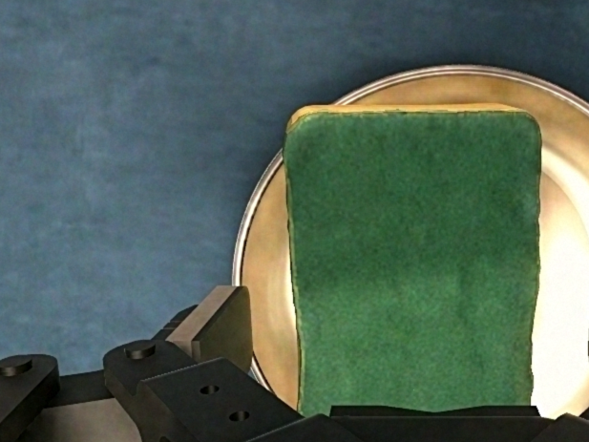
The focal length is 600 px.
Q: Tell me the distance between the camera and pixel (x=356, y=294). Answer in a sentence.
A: That's 156 mm.
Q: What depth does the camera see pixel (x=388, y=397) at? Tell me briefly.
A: Close to 163 mm.
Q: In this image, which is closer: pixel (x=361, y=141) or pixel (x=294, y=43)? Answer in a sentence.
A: That would be pixel (x=361, y=141).
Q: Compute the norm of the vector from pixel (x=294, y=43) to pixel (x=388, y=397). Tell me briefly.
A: About 109 mm.
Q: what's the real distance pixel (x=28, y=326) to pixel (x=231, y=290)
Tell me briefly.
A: Approximately 110 mm.
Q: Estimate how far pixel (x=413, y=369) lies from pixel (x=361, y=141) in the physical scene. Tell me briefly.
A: ~64 mm
